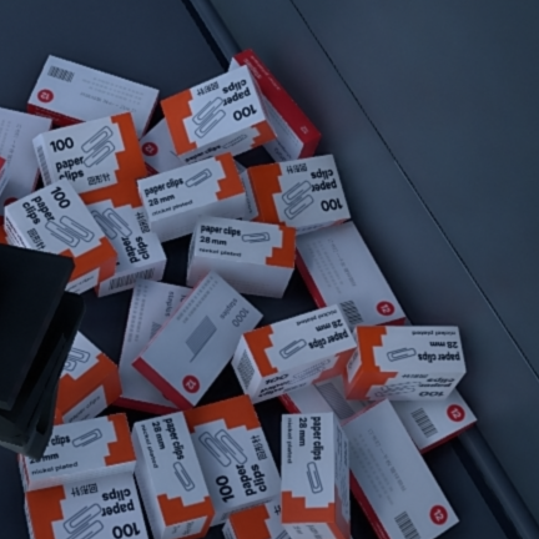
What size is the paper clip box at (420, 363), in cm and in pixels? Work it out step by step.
True size ≈ 5.6 cm
Edge pixels: (348, 363), (464, 363)
Size in pixels = 464 - 348 = 116 px
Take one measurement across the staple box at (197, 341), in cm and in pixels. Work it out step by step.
True size ≈ 3.6 cm
Edge pixels: (169, 318), (226, 364)
Size in pixels = sqrt((226 - 169)^2 + (364 - 318)^2) = 73 px
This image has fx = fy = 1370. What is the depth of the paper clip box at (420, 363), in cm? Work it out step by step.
Depth = focal length * true size / size in pixels = 1370 * 5.6 / 116 = 66.1 cm
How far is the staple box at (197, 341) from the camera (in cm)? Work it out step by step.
Depth = focal length * true size / size in pixels = 1370 * 3.6 / 73 = 67.6 cm
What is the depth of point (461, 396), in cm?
70.5
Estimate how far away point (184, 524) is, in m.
0.63
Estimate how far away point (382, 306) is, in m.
0.71
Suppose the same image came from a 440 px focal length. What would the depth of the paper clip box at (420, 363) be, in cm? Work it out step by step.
Depth = focal length * true size / size in pixels = 440 * 5.6 / 116 = 21.2 cm
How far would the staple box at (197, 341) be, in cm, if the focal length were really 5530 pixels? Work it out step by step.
Depth = focal length * true size / size in pixels = 5530 * 3.6 / 73 = 272.7 cm
